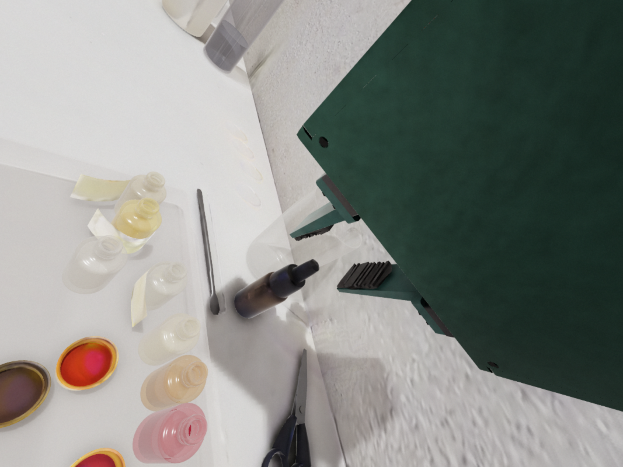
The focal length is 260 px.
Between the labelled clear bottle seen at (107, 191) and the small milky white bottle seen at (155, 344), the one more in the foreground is the small milky white bottle.
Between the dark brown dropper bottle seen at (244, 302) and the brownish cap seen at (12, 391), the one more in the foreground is the brownish cap.
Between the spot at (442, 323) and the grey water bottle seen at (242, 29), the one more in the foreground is the spot at (442, 323).
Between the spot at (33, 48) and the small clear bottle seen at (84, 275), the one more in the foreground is the small clear bottle seen at (84, 275).
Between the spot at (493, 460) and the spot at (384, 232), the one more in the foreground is the spot at (384, 232).
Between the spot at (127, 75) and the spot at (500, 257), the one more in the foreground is the spot at (500, 257).
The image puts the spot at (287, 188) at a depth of 380 mm.
